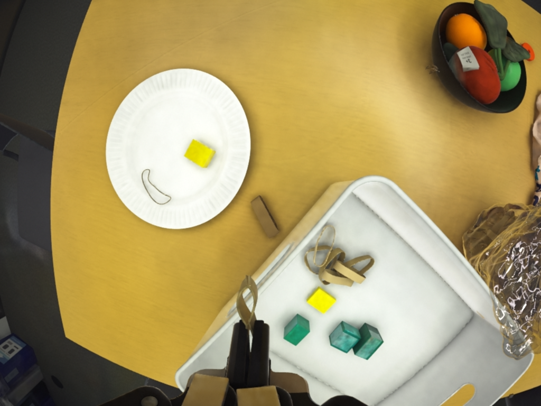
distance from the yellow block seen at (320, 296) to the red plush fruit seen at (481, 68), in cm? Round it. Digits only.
36
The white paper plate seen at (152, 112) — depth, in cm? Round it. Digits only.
35
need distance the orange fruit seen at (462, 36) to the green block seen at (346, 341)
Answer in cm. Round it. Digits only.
46
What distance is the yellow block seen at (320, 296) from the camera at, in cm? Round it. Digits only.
35
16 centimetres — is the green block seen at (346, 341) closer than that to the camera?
no
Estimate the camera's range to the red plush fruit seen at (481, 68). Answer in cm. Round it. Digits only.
21
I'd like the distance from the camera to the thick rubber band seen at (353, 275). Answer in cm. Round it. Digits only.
32
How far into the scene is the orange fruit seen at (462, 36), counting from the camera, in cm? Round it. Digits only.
24
